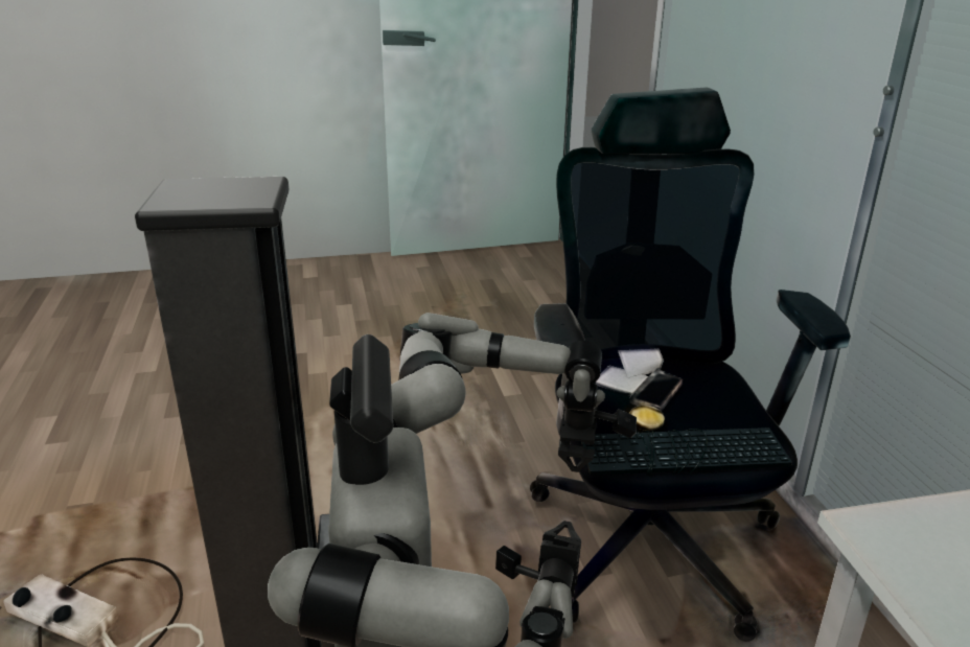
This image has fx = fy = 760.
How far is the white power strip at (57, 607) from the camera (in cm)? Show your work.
True span: about 23.6 cm
Edge pixels: (16, 589), (107, 629)
Span in pixels = sqrt((107 - 16)^2 + (629 - 589)^2) = 99 px
Distance from the camera = focal length * true span / span in pixels = 760 * 23.6 / 99 = 181.2 cm
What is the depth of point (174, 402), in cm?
256.9
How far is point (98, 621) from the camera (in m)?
1.704
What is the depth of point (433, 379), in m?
1.061
